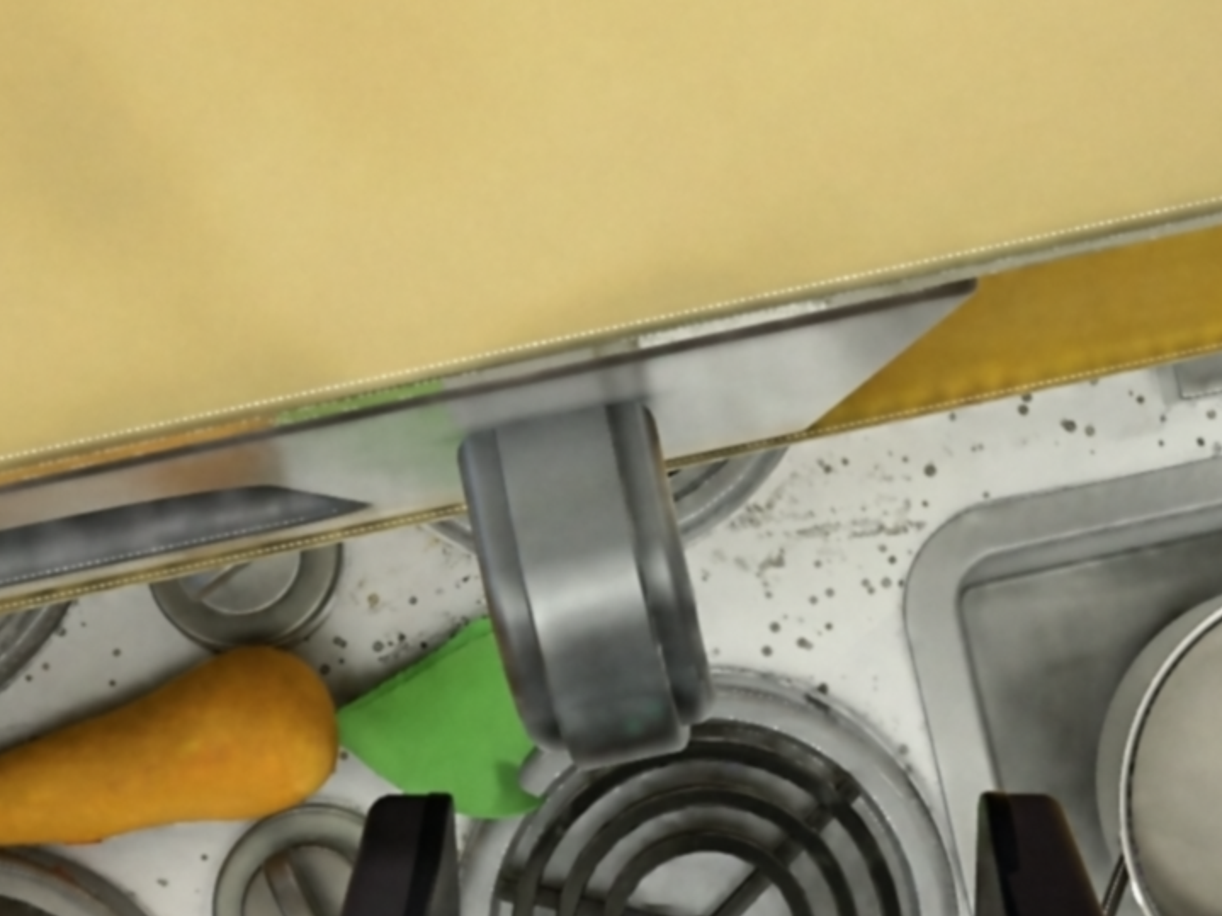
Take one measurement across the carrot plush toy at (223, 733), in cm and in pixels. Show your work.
True span ≈ 4.3 cm
Edge pixels: (214, 656), (234, 822)
Span in the image = sqrt((234 - 214)^2 + (822 - 656)^2) = 167 px
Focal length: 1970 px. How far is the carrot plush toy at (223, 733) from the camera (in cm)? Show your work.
Depth = focal length * true span / span in the image = 1970 * 4.3 / 167 = 50.7 cm
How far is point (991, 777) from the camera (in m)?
0.529
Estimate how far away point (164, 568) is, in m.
0.293
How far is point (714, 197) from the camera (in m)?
0.120
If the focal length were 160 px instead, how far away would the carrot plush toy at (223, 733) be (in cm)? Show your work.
Depth = focal length * true span / span in the image = 160 * 4.3 / 167 = 4.1 cm
